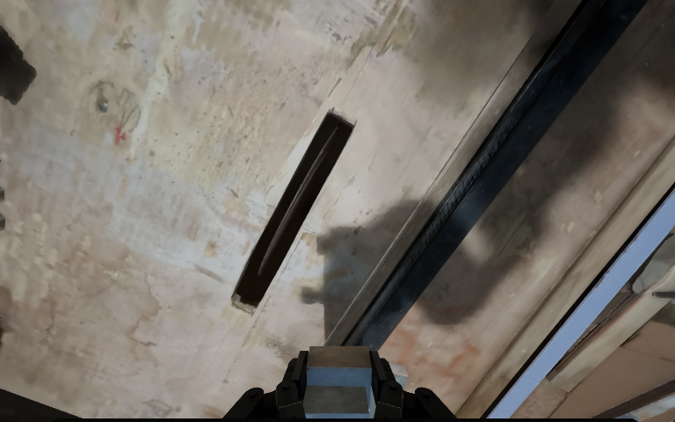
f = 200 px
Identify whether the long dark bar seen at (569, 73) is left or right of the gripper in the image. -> right
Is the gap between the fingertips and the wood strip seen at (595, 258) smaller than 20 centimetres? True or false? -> false
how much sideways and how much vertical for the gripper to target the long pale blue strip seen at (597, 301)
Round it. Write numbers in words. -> right: thirty-nine centimetres and up: one centimetre
